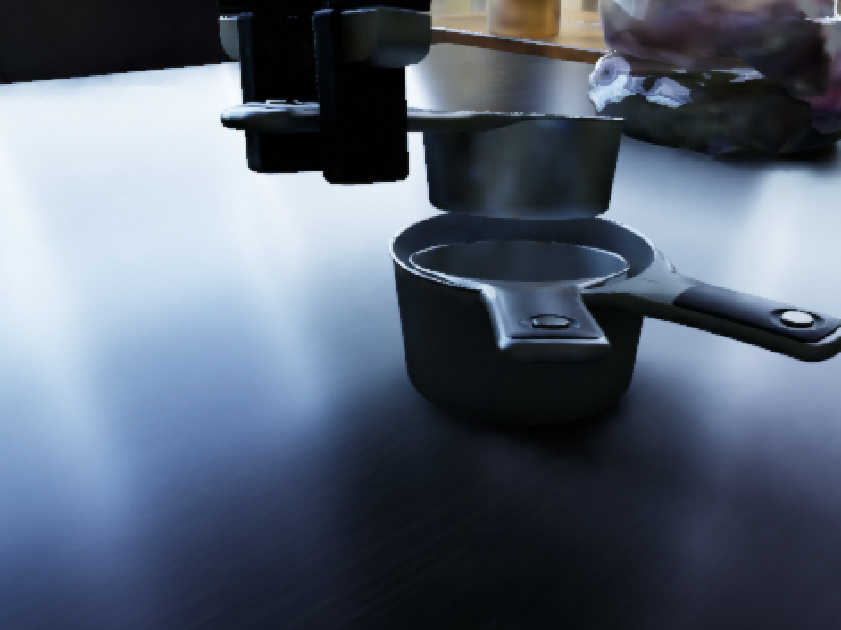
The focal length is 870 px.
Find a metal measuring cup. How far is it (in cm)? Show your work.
Position in the image: (550, 152)
Endpoints: (425, 161), (615, 170)
Size in pixels = sqrt((615 - 425)^2 + (170 - 161)^2) = 190 px
Actual size ≈ 5.8 cm
Depth = focal length * actual size / size in pixels = 870 * 5.8 / 190 = 26.6 cm
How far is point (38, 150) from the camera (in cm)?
55.9
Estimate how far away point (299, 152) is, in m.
0.226
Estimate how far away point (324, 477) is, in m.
0.244
